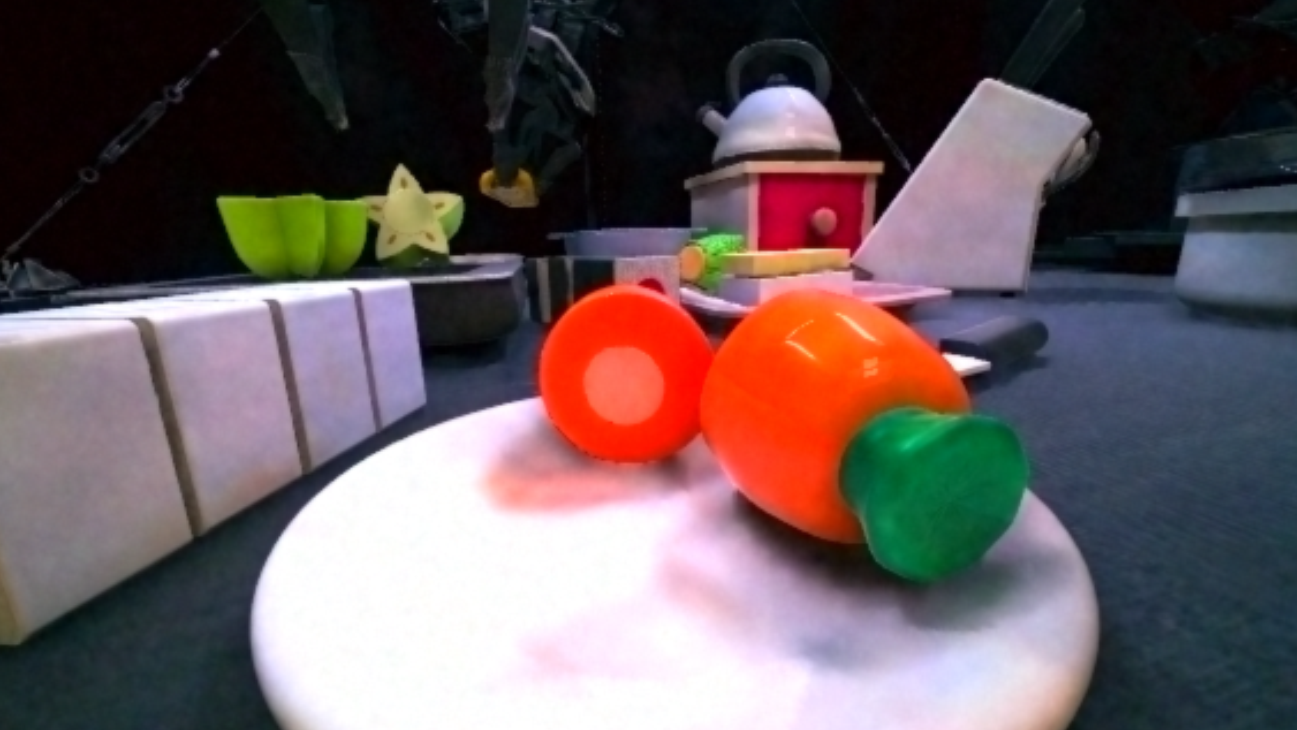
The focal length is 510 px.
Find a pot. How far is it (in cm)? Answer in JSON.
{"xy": [1282, 256], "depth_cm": 21.1}
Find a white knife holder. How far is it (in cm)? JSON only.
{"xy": [975, 185], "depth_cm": 32.2}
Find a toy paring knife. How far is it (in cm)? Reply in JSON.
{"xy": [964, 351], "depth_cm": 15.4}
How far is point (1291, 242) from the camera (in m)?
0.208
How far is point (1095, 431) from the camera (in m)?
0.114
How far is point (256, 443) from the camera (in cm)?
9.2
